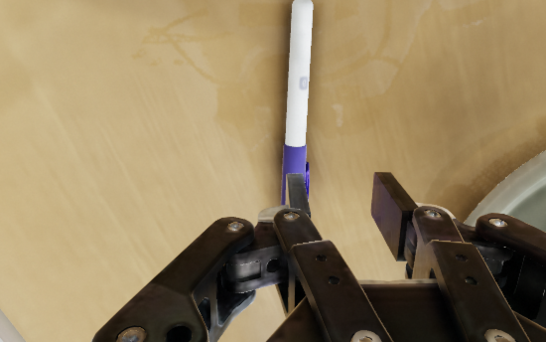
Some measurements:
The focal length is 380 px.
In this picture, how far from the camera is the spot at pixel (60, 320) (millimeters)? 261 millimeters.
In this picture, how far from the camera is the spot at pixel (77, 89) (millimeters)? 204 millimeters.
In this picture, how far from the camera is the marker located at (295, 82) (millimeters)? 198 millimeters.
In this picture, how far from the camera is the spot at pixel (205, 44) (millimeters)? 199 millimeters.
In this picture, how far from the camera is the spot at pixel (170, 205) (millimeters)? 233 millimeters.
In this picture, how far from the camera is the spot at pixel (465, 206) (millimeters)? 243 millimeters.
